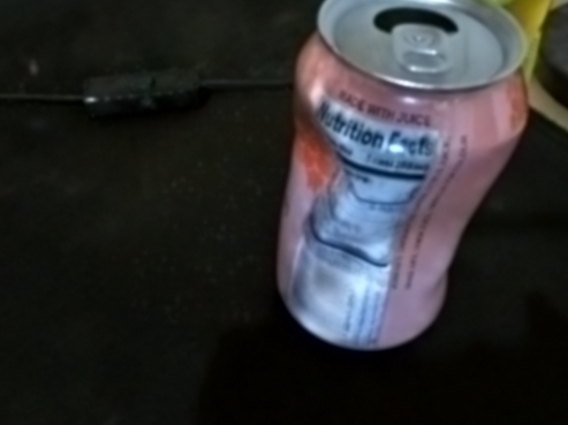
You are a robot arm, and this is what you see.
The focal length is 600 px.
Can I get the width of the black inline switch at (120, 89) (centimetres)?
2.1 cm.
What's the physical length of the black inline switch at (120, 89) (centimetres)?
5.7 cm.
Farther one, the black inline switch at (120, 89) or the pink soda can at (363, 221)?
The black inline switch.
